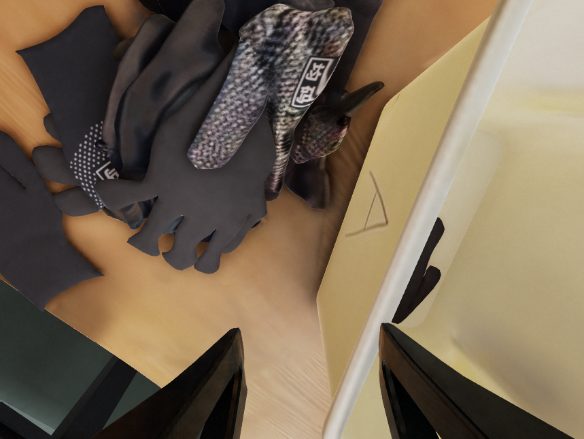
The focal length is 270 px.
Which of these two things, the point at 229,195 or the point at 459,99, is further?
the point at 229,195

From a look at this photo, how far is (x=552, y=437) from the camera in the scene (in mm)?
40

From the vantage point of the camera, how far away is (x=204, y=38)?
0.165 m

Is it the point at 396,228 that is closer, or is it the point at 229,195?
the point at 396,228

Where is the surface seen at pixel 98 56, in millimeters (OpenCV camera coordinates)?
(-148, -123, 212)

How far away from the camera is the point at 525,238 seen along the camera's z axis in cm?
23.2

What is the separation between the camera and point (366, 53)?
0.789 feet

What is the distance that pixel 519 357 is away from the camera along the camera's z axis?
0.210 meters

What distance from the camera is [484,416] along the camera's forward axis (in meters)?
0.045

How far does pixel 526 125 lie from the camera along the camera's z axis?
23.9 cm

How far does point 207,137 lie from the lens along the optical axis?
0.170 m

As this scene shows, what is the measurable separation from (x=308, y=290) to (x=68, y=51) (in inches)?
11.31

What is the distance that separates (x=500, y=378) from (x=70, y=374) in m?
0.756

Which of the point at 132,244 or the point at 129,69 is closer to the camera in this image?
the point at 129,69

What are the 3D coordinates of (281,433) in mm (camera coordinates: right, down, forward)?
(-15, 275, 323)

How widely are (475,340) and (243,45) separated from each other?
1.015 feet

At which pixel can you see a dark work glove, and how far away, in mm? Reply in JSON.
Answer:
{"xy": [10, 218], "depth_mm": 233}

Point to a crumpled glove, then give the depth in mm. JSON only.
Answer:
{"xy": [309, 53], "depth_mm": 179}

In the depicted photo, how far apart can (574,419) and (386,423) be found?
125 millimetres
